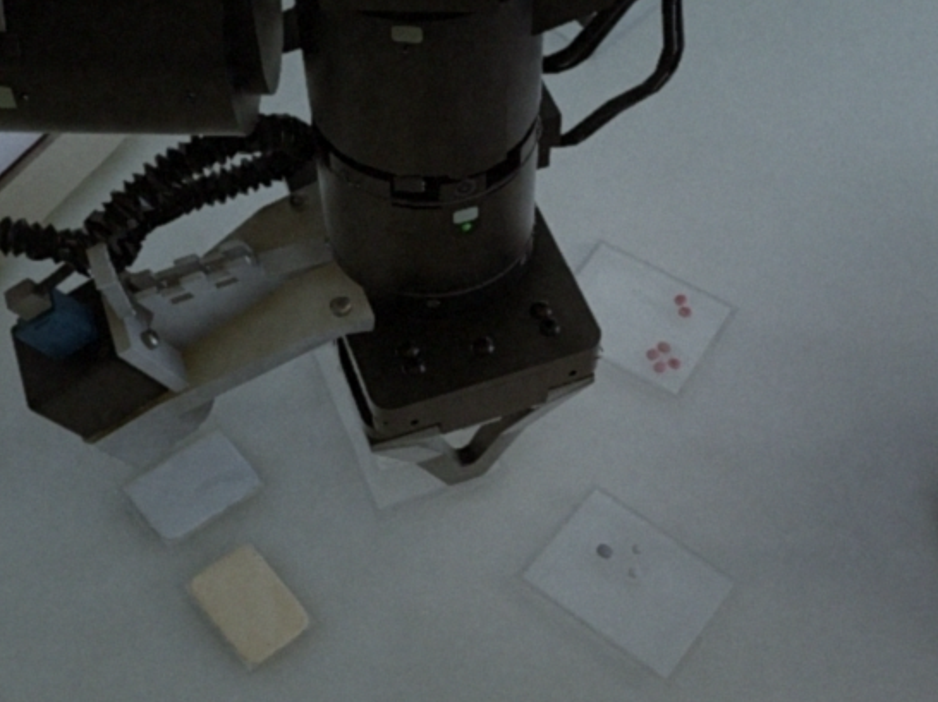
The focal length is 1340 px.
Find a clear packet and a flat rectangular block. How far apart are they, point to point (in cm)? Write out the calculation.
Clear packet: at (586, 551), depth ≈ 44.1 cm
Flat rectangular block: at (181, 493), depth ≈ 44.0 cm
Difference in the image plane ≈ 13.5 cm
Depth difference = 44.1 - 44.0 = 0.1 cm
Total distance = √(difference in the image plane² + depth difference²) = √(13.5² + 0.1²) = 13.5 cm
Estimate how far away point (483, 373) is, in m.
0.351
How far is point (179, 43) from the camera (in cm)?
28.1
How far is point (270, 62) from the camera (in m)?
0.307
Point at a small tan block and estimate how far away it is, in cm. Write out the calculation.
Position in the image: (256, 618)
Opposite edges: (214, 631), (283, 577)
Span in the image = √((283 - 214)² + (631 - 577)²) = 88 px
Actual span ≈ 2.7 cm
Depth = focal length · actual span / span in the image = 1340 · 2.7 / 88 = 41.1 cm
